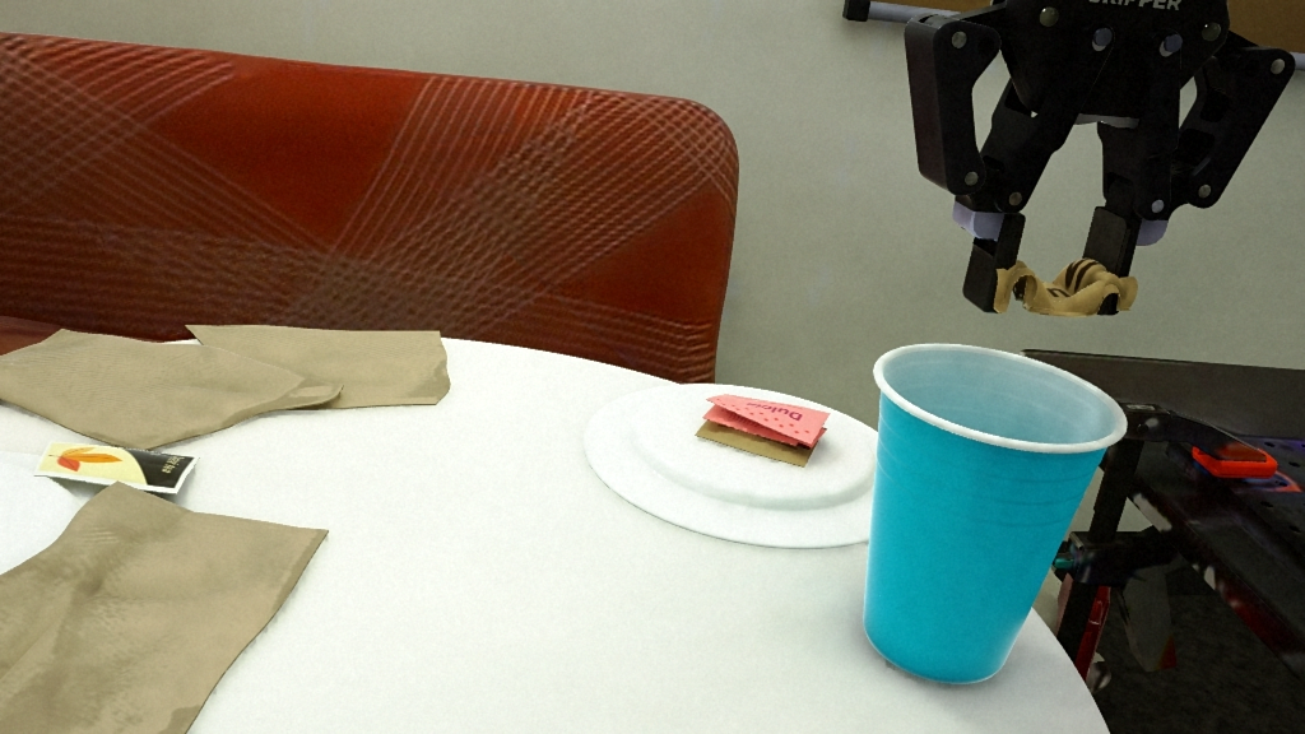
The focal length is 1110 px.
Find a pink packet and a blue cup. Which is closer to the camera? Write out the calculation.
Pink packet: at (769, 412), depth ≈ 60.6 cm
Blue cup: at (1002, 464), depth ≈ 39.8 cm
Comparison: 39.8 < 60.6
Closer to the camera: blue cup
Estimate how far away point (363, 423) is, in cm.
60.2
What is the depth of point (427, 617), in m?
0.453
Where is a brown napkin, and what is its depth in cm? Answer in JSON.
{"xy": [187, 405], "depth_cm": 58.6}
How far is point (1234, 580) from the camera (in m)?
0.568
